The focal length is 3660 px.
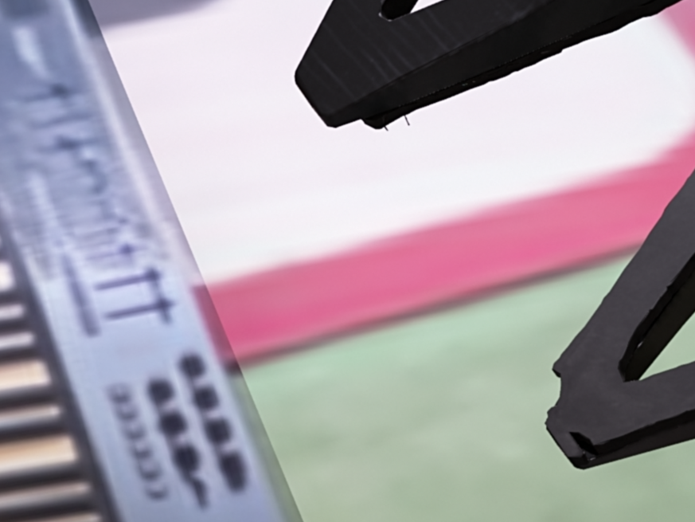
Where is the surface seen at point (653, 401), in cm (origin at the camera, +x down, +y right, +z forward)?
(2.2, 4.7, 56.7)

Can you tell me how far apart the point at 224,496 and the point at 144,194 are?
0.906 feet

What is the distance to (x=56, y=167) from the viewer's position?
7.704ft

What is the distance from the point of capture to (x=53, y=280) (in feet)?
7.442

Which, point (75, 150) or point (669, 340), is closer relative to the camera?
point (669, 340)

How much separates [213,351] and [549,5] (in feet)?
5.687

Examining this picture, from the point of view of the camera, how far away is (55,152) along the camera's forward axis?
235.9 cm

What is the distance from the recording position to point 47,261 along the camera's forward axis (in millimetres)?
2282

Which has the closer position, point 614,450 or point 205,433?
point 614,450

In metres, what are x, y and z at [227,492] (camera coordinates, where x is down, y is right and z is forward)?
(0.134, -0.070, 2.125)

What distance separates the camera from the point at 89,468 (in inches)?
84.34

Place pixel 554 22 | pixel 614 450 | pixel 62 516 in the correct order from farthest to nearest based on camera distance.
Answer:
pixel 62 516, pixel 614 450, pixel 554 22

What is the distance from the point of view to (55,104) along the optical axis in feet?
7.860

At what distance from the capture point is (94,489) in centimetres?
212.9

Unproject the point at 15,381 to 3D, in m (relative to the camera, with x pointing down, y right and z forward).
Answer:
(0.072, -0.199, 2.200)

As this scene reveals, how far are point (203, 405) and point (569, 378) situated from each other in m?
1.610

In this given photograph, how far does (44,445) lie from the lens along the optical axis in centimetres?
215.7

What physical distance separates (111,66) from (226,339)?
0.279 m

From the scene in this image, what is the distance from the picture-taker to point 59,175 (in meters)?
2.342

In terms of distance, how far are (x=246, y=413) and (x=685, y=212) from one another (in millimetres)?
1596

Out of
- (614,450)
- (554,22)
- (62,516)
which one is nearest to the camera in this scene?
(554,22)

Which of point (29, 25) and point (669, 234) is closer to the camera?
point (669, 234)

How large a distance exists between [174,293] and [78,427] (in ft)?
0.420
